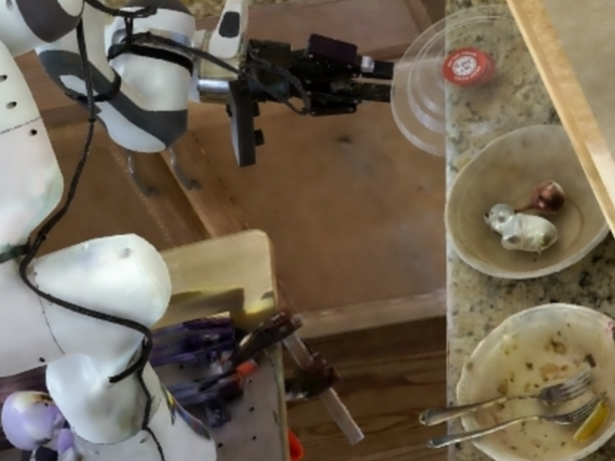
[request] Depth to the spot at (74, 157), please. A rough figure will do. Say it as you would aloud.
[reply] Five hundred centimetres.
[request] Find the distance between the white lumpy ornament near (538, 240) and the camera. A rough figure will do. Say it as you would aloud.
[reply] Four hundred twenty-seven centimetres.
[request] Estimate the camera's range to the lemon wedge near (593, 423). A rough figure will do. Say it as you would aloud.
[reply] Four hundred fourteen centimetres.
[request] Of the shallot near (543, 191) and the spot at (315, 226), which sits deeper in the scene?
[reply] The spot at (315, 226).
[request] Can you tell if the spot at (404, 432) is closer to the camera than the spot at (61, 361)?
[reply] No.
